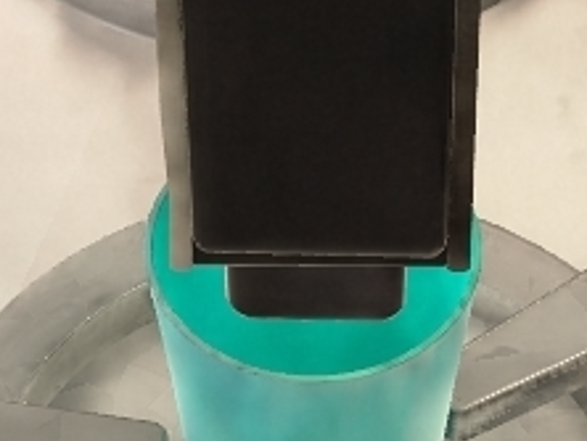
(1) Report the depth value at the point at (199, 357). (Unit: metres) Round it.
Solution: 0.48 meters
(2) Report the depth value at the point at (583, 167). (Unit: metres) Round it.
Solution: 0.60 meters
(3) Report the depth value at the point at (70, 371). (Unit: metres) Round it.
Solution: 0.57 meters
